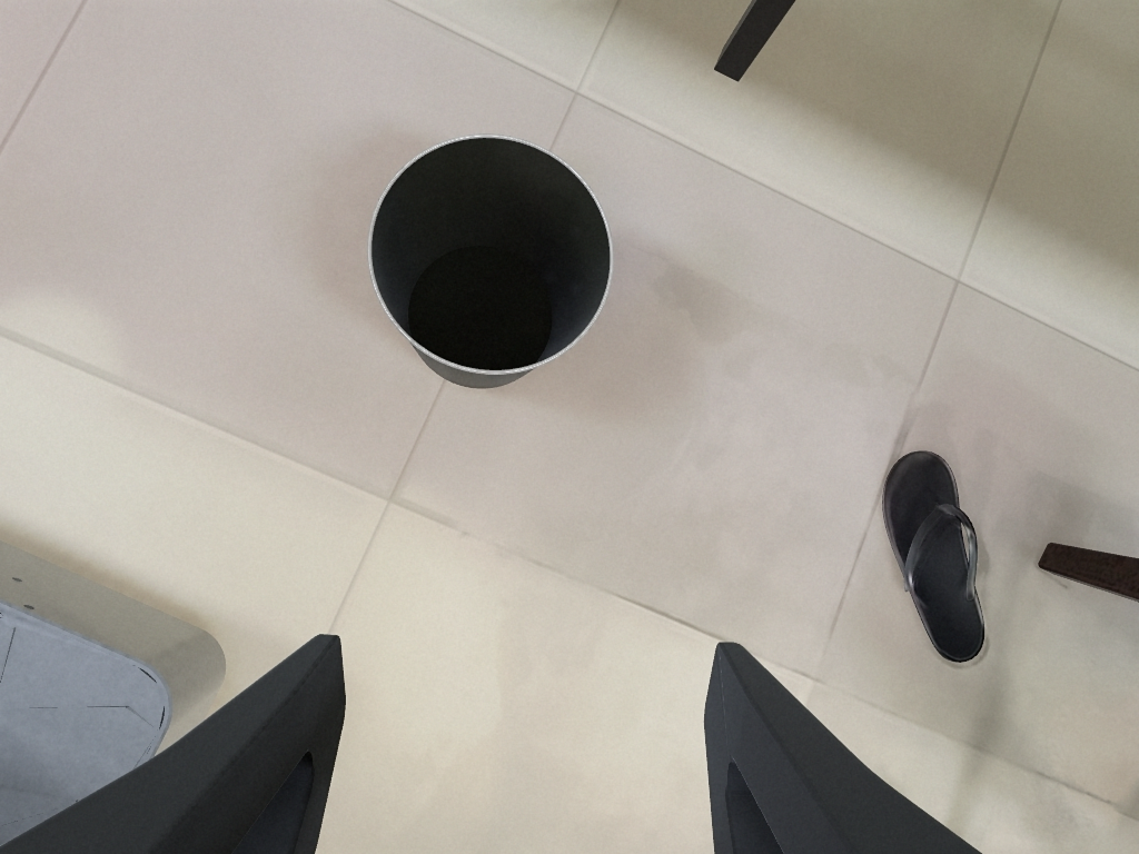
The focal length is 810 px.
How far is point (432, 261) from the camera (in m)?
1.06
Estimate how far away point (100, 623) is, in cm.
79.7
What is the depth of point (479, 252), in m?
1.07
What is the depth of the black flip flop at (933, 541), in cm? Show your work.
Real size: about 29.3 cm
Edges: (906, 454), (970, 659)
Apparent size = sqrt((970 - 906)^2 + (659 - 454)^2) = 215 px
Distance from the camera = focal length * real size / apparent size = 810 * 29.3 / 215 = 110.4 cm
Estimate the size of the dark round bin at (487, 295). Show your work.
Real size: about 27.9 cm
Edges: (421, 151), (559, 356)
Apparent size = sqrt((559 - 421)^2 + (356 - 151)^2) = 247 px
